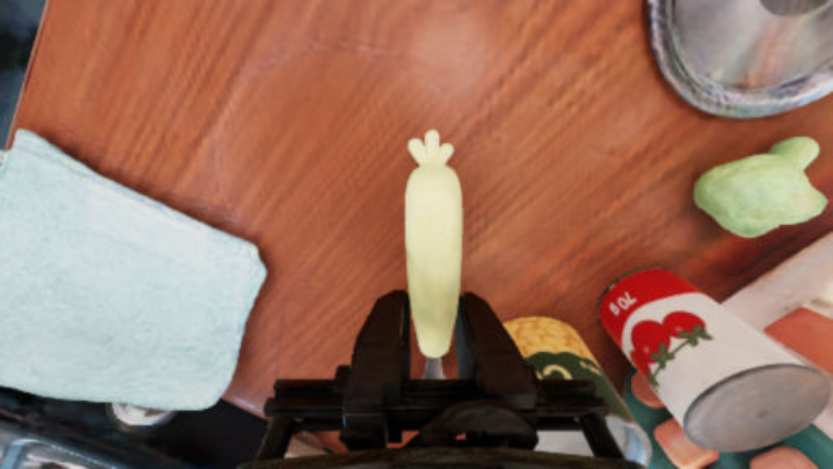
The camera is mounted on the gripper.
The arm's lateral step to align the jaws with the light blue folded towel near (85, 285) is 0.159 meters left.
Only counting the approach direction, the light blue folded towel is forward of the fingertip plane by 0.010 meters.
